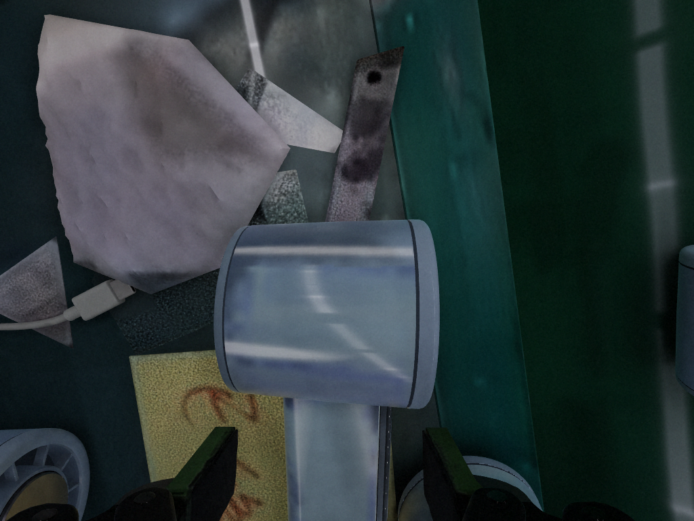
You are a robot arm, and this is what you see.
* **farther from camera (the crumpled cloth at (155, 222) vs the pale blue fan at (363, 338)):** The crumpled cloth
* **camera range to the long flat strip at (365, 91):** 6 in
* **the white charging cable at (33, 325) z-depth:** 6 in
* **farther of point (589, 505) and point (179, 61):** Point (179, 61)
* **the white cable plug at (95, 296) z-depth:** 6 in
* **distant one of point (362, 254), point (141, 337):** Point (141, 337)
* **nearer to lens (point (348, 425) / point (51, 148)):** Point (348, 425)
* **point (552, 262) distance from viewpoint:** 7 in
